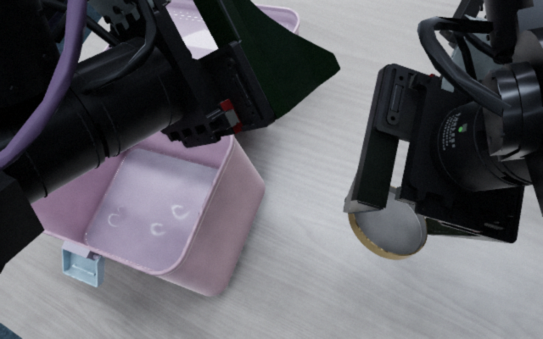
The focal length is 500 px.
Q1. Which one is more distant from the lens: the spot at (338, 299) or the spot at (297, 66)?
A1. the spot at (338, 299)

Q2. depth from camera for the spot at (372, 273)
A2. 0.508 m

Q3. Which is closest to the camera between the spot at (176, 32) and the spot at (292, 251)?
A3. the spot at (176, 32)

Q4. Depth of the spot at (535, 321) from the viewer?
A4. 0.451 m

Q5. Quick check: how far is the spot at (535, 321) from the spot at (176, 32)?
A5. 0.401 m

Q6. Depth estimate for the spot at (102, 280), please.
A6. 0.476 m

